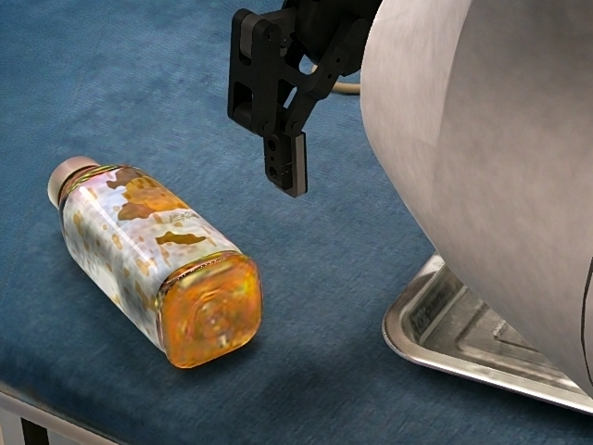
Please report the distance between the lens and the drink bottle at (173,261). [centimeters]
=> 88 centimeters
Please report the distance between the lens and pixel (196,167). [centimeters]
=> 108 centimeters
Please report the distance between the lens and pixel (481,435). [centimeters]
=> 85 centimeters
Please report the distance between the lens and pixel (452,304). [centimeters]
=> 94 centimeters
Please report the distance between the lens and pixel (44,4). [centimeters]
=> 129 centimeters
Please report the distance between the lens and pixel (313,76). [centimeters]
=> 82 centimeters
